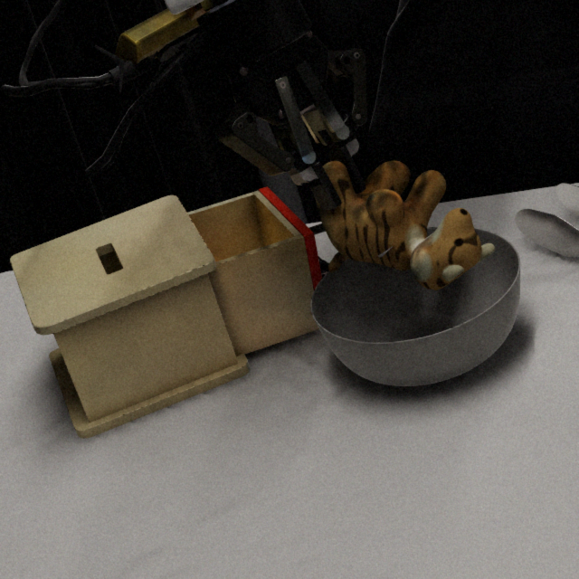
How far apart are the spot at pixel (232, 332) and the brown striped toy tiger at pixel (392, 231) in real space, point to point? -> 0.7 ft
distance camera the brown striped toy tiger at pixel (392, 231) -> 4.3 ft
From the camera's point of view, which is nearer: the spot at pixel (180, 419) or the spot at pixel (569, 47)? -> the spot at pixel (180, 419)
Along the viewing direction, how far away is the light wooden box at pixel (183, 328)? -> 4.6 ft
Give me the range from the camera to the spot at pixel (293, 215). -> 4.8 ft
Please tell me whether the spot at pixel (71, 44) or the spot at pixel (305, 70) is farther from the camera. -> the spot at pixel (71, 44)
